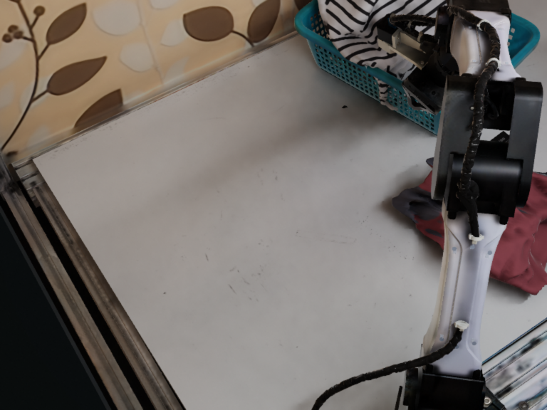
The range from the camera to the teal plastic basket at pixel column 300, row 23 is 1.29 m.
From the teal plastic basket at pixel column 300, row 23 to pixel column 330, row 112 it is 0.16 m.
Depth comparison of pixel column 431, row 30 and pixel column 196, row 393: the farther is pixel column 431, row 30.
